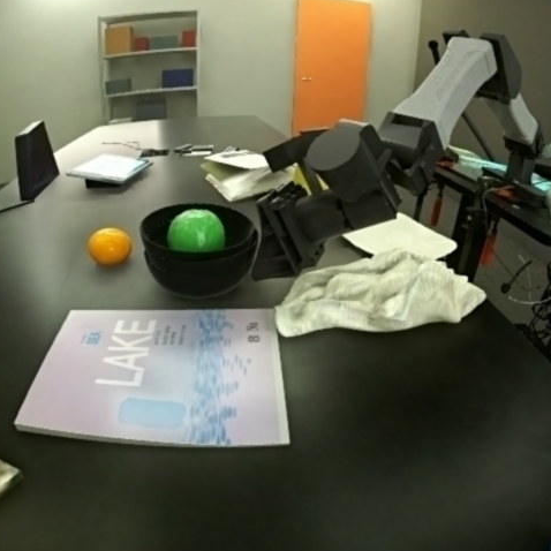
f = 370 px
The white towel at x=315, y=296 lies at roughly 49.6 centimetres from the camera.
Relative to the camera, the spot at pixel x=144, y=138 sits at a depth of 178.3 centimetres.
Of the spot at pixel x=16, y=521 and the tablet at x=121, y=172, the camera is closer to the spot at pixel x=16, y=521.
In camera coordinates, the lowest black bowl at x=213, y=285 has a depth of 48.6 centimetres.
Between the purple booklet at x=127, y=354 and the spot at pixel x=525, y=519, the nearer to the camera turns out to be the spot at pixel x=525, y=519.
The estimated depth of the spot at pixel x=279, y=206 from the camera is 40.3 centimetres.
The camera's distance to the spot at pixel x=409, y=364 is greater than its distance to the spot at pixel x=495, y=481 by 14.6 centimetres.
